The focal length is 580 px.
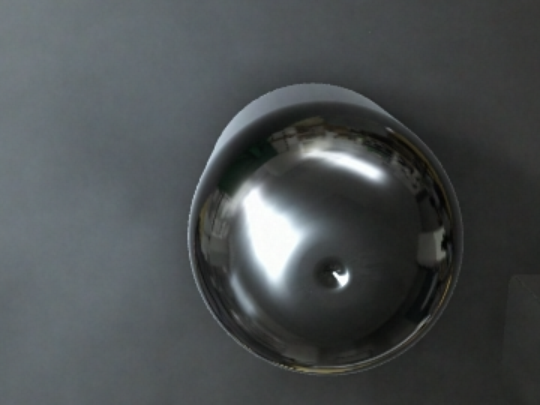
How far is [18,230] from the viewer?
151 mm

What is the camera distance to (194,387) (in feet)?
0.534

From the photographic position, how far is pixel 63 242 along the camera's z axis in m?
0.151

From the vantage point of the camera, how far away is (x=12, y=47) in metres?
0.137

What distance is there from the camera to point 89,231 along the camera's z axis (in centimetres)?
15.1

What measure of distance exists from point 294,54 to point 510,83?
0.053 m

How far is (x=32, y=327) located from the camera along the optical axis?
0.158 meters

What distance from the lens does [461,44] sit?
13.6cm

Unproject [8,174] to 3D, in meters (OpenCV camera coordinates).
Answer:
(-0.066, -0.008, 0.146)

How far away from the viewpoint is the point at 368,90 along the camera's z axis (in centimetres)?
14.0

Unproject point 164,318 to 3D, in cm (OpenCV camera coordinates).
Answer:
(-2.8, 2.9, 15.7)

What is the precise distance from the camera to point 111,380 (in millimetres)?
162

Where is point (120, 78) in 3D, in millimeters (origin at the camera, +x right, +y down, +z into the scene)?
(-37, -31, 139)
